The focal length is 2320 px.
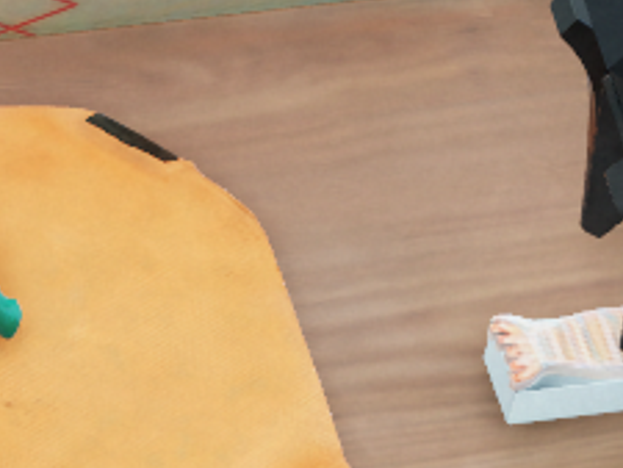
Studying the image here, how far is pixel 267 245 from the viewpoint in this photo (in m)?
0.997

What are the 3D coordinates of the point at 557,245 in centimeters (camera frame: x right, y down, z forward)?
(10.9, 0.5, 102.5)

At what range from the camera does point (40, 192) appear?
100.8cm

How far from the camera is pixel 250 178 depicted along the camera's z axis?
1031mm

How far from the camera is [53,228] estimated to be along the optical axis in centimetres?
99.4

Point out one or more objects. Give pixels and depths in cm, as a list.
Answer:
- white block (560, 383): 94.1 cm

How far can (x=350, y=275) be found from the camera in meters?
0.999

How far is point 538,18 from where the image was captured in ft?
3.692

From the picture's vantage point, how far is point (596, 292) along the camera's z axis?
1.008m

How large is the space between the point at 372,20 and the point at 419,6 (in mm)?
26

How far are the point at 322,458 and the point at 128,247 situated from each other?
136 mm

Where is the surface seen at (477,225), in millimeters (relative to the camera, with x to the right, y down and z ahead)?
(74, -4, 1027)

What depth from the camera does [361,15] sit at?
1.112m
